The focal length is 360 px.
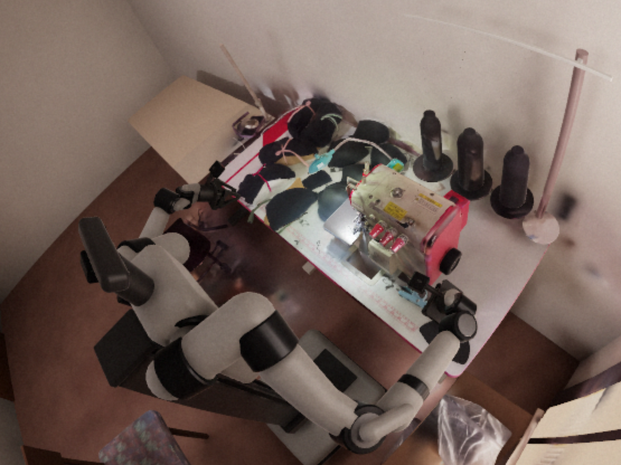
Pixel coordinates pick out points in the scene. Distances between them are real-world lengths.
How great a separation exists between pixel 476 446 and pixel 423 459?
0.176m

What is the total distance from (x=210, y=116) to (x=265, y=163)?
27.67 inches

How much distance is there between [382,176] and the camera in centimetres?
89.6

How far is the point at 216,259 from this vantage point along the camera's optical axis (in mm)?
2008

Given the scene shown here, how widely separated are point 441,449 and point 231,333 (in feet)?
2.757

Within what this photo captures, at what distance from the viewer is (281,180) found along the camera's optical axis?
4.335 feet

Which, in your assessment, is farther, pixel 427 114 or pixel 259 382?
pixel 259 382

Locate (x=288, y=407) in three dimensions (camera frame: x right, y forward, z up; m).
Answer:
(-0.077, 1.213, -0.641)

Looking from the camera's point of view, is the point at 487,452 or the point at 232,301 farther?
the point at 487,452

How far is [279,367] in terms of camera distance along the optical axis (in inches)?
19.60

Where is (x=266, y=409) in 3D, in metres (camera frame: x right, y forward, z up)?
(-0.140, 1.094, -0.590)

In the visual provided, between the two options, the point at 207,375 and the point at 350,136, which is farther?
the point at 350,136

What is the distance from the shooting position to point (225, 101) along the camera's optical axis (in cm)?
186.1

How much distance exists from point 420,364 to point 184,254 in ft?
1.831

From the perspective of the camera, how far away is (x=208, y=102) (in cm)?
191.6

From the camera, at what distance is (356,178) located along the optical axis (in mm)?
1193

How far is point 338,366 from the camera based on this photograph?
1.475 meters
